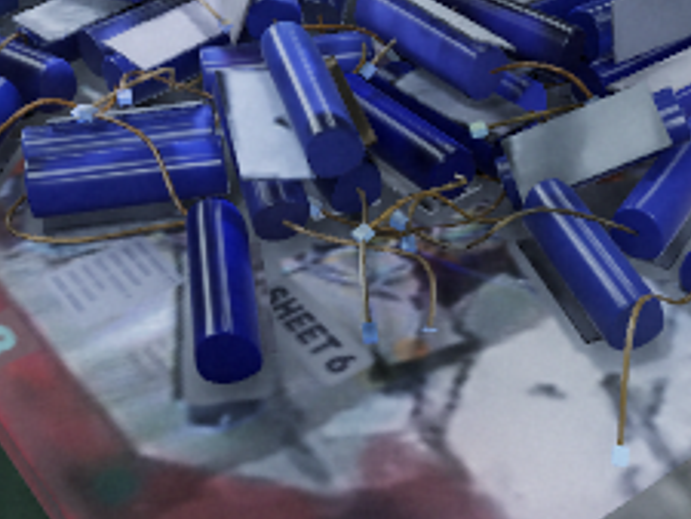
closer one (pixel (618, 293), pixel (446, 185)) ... pixel (618, 293)
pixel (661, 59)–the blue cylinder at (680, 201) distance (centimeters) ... 8.8
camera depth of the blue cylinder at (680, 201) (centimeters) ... 39.9
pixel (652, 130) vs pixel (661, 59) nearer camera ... pixel (652, 130)
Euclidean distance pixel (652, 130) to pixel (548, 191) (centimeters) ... 3.9
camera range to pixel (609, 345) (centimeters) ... 36.7
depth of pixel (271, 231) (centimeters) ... 41.7
